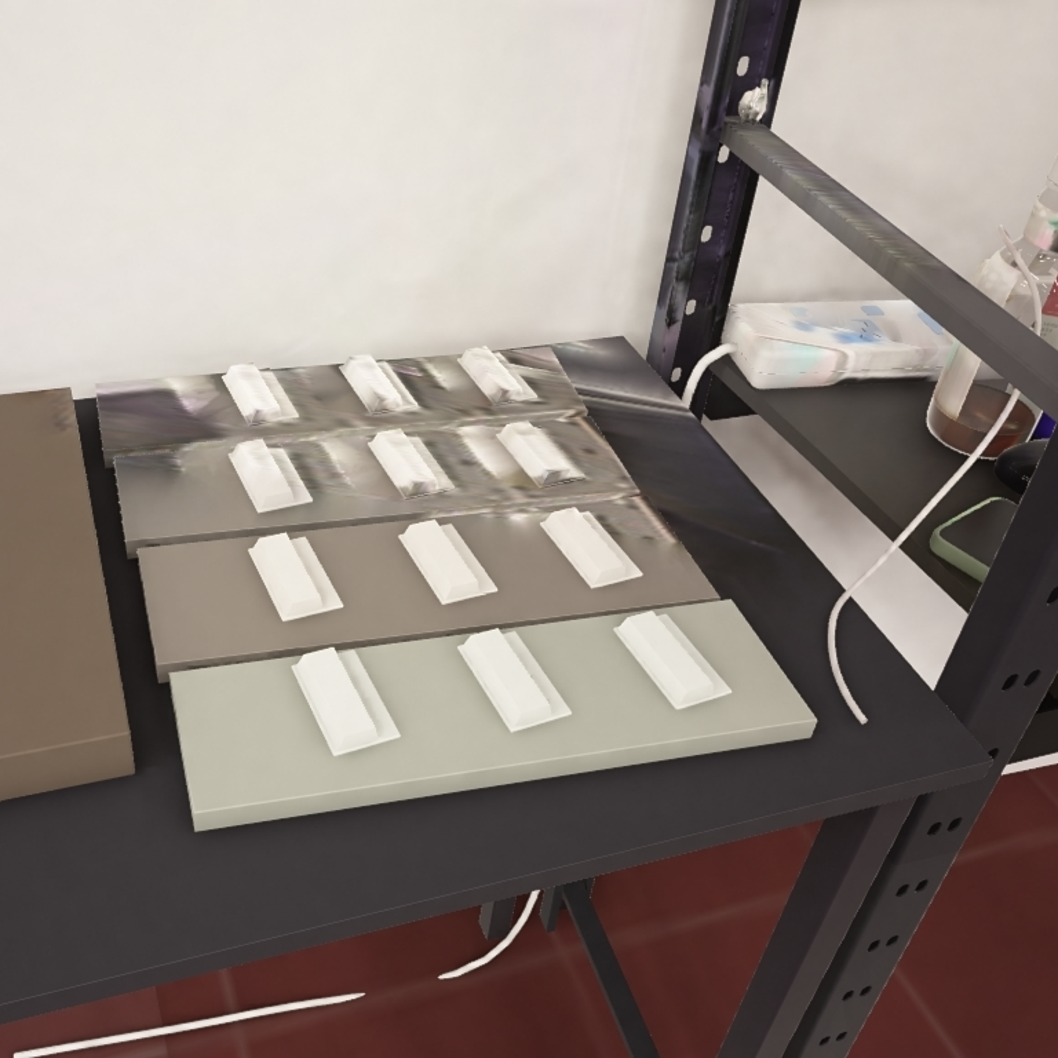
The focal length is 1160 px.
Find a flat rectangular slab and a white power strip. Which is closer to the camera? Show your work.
Flat rectangular slab: at (358, 747), depth ~ 54.6 cm
White power strip: at (871, 327), depth ~ 87.9 cm
Comparison: 54.6 < 87.9
Closer: flat rectangular slab
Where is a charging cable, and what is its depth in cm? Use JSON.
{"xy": [843, 598], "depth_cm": 67.5}
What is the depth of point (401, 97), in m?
0.786
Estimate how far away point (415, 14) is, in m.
0.755
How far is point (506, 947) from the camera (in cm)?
135.7
